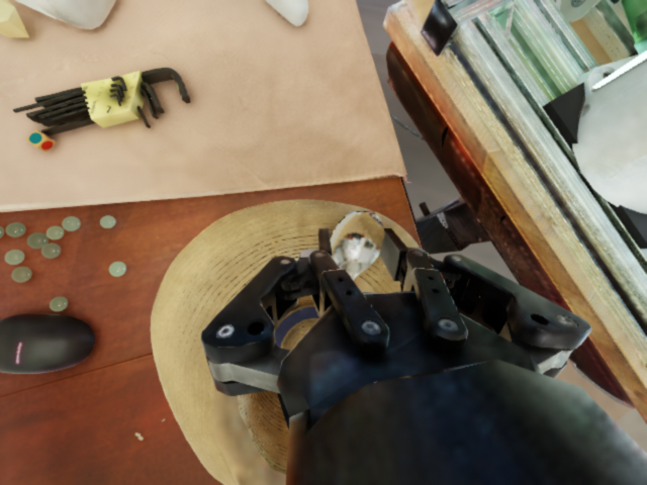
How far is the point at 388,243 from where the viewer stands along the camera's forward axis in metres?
0.155

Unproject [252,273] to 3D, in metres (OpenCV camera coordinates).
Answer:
(-0.061, 0.026, 0.201)

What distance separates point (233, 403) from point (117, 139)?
35.9 cm

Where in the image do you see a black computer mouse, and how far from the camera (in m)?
(65, 335), 0.266 m

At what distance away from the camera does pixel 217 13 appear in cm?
34.8

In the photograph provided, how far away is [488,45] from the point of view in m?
0.248

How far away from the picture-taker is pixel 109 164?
1.022 ft

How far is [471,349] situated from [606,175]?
0.923ft

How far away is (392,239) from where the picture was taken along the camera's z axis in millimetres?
150

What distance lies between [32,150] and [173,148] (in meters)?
0.175

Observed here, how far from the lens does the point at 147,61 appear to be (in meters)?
0.331

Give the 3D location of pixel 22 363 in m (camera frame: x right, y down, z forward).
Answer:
(-0.322, 0.129, 0.251)

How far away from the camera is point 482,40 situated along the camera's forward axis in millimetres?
249

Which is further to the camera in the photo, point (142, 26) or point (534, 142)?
point (142, 26)

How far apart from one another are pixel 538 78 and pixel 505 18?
7.7 centimetres

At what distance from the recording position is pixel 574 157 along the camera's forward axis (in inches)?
9.50

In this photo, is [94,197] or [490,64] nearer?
[490,64]

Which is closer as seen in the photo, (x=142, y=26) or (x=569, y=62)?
(x=569, y=62)
